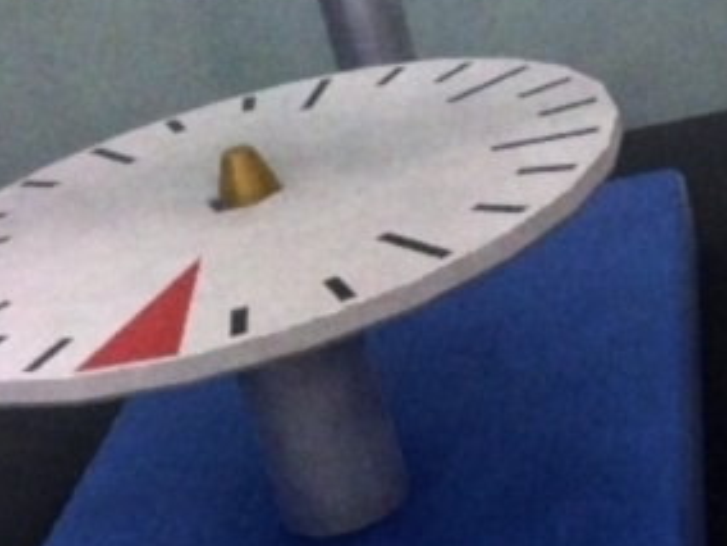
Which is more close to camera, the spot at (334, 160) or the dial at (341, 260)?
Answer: The dial at (341, 260).
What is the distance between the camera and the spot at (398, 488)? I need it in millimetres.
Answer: 300 mm.
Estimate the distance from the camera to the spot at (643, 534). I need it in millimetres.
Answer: 271 mm.
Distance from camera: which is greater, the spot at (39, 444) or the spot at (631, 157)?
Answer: The spot at (631, 157).
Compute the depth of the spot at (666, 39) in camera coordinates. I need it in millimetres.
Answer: 504 mm.
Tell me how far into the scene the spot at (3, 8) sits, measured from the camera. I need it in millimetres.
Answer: 528 mm.
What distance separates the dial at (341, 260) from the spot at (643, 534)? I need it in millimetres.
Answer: 61 mm.
